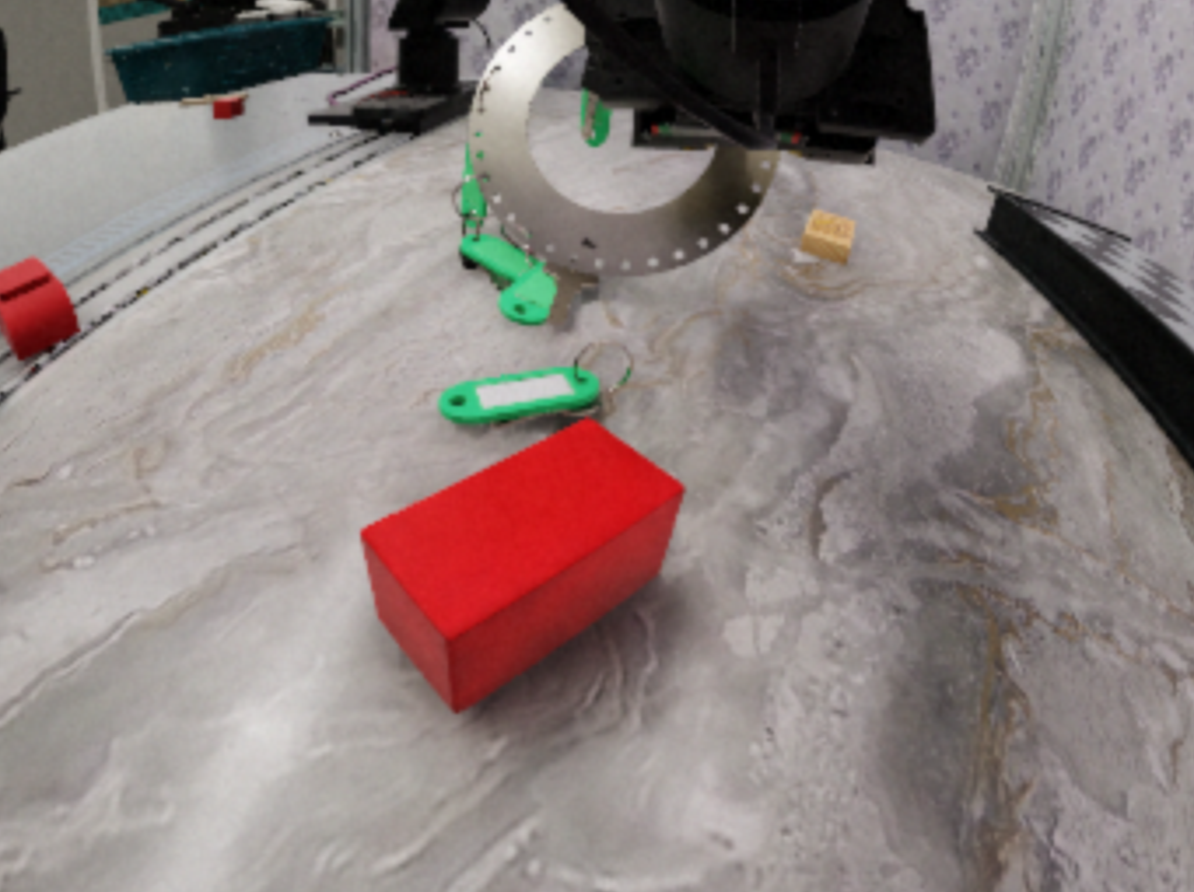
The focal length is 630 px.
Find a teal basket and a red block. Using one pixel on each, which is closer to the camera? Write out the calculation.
Teal basket: pixel (190, 68), depth ≈ 64.6 cm
Red block: pixel (463, 596), depth ≈ 10.0 cm
Comparison: 10.0 < 64.6
Answer: red block
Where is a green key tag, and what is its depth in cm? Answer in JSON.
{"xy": [554, 397], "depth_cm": 18.9}
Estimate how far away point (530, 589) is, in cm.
10.3
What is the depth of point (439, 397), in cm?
19.6
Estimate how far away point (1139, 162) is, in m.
0.45
